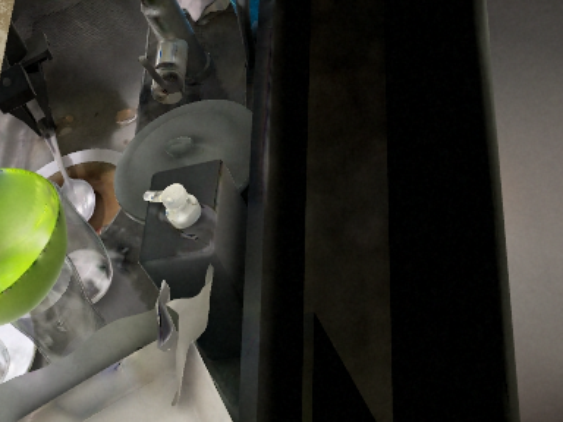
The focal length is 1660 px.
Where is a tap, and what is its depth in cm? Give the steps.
Location: (164, 60)
Edge pixels: (162, 39), (162, 102)
Size in pixels = 102 − 39 = 63 px
True size ≈ 6.6 cm
Depth = focal length × true size ÷ size in pixels = 1660 × 6.6 ÷ 63 = 173.9 cm
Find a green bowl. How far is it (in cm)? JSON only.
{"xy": [8, 267], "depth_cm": 145.0}
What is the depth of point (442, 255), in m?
2.068
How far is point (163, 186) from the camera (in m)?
1.390
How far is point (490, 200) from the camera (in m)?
2.515
